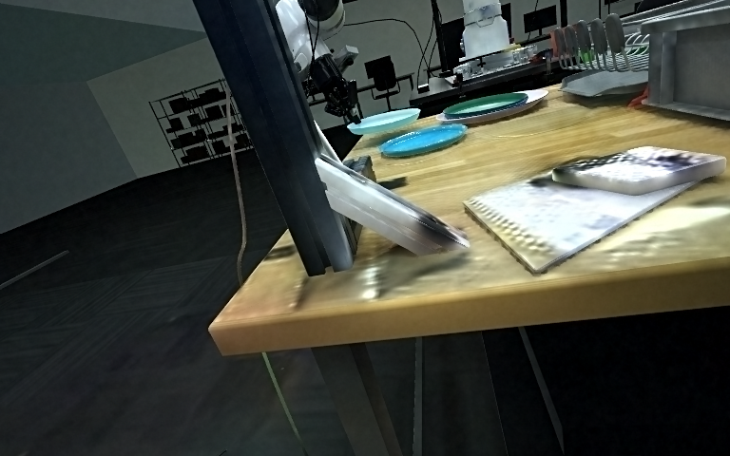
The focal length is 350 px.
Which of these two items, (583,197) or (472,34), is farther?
(472,34)

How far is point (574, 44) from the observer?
686 mm

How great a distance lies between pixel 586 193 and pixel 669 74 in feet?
0.976

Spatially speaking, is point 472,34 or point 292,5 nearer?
point 292,5

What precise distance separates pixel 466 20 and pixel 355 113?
1.908 ft

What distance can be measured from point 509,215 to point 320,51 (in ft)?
2.470

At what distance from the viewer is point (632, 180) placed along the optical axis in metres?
0.285

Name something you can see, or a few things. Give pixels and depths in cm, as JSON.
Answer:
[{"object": "dark green plate", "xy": [482, 104], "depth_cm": 88.6}, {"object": "bright blue plate", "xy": [442, 132], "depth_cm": 75.0}, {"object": "light turquoise plate", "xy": [396, 116], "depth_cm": 94.4}, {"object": "white rectangular slab", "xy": [551, 218], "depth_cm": 28.9}, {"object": "dish rack", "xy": [624, 79], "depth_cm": 64.6}, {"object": "light purple plate", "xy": [532, 97], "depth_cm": 81.4}]

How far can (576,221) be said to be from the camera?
0.902 ft

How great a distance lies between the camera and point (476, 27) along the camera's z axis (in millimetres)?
1146

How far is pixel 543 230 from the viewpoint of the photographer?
276 millimetres

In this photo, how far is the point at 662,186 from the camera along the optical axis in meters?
0.283

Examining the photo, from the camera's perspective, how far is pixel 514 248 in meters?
0.261

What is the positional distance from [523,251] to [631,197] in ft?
0.380

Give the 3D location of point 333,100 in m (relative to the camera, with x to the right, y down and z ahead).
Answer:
(-0.084, -0.338, 0.927)

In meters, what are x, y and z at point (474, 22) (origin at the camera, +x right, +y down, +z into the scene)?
(0.357, -0.670, 1.141)

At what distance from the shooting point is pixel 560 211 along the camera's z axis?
0.297m

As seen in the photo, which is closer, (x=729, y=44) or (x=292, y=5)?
(x=729, y=44)
